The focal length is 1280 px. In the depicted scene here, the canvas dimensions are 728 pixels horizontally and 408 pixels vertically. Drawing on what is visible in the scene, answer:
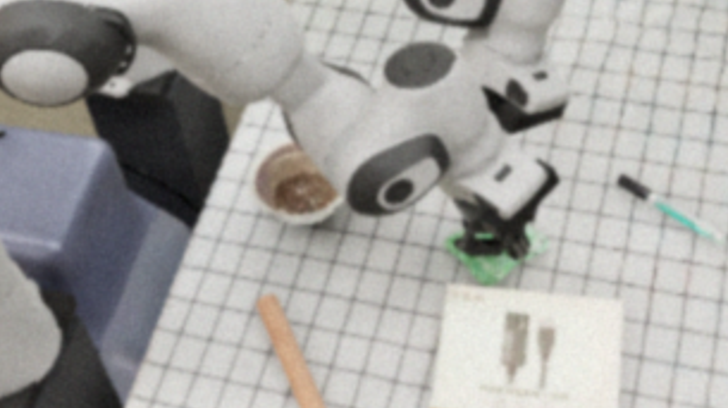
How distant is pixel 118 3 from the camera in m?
1.012

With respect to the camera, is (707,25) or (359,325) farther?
(707,25)

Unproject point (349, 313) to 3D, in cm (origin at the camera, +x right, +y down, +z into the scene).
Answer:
(-1.7, 13.2, 154.0)

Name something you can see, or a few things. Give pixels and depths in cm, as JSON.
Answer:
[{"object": "bowl", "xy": [261, 165], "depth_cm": 162.9}]

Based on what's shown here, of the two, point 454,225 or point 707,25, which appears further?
point 707,25

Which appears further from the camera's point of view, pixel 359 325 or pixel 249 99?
pixel 359 325

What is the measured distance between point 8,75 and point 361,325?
2.149 feet

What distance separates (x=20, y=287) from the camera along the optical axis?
143.3 centimetres

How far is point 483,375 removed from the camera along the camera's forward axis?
143.6 cm

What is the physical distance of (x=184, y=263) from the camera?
5.256 feet

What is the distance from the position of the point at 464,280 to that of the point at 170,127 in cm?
52.1

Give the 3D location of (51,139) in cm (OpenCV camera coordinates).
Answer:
(-41.9, -8.6, 170.3)

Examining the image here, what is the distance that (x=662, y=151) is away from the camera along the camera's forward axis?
1653 mm

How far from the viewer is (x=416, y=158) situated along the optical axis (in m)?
1.251

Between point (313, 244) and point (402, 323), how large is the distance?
0.161 meters

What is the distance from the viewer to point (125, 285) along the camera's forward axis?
178.2 cm

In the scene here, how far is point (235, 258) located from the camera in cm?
160.1

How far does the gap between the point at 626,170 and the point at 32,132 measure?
2.575 feet
